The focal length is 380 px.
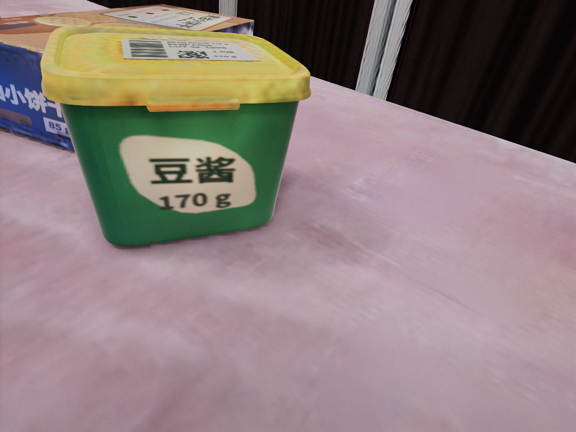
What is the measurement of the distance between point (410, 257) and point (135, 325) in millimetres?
115

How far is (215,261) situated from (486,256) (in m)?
0.12

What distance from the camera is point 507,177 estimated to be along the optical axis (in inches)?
9.75

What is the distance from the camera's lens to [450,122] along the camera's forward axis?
324 mm

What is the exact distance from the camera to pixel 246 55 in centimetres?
14.5

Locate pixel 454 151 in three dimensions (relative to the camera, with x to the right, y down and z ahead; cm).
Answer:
(12.1, -4.7, 27.4)

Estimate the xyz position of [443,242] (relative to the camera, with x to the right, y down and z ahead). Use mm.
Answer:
(74, 12, 180)

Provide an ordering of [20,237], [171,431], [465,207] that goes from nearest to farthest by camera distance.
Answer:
[171,431] → [20,237] → [465,207]

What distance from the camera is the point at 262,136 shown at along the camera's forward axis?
139 millimetres

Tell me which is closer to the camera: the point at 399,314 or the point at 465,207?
the point at 399,314

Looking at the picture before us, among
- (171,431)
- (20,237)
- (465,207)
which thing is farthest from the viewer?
(465,207)

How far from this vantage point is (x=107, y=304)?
0.419 feet

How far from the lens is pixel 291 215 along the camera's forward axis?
0.18m

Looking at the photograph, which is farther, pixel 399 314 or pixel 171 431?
pixel 399 314

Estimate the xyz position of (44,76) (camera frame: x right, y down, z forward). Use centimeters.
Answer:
(-6.9, -3.9, 10.6)

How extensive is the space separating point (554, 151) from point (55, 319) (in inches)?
23.88

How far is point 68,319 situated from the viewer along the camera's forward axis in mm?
121

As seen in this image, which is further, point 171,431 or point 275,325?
point 275,325

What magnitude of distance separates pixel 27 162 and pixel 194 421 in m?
0.17

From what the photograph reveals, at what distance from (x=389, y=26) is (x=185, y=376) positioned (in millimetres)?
559

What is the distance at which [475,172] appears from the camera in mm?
248

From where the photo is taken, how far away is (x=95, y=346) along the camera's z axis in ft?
0.38

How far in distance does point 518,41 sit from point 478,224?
421 millimetres
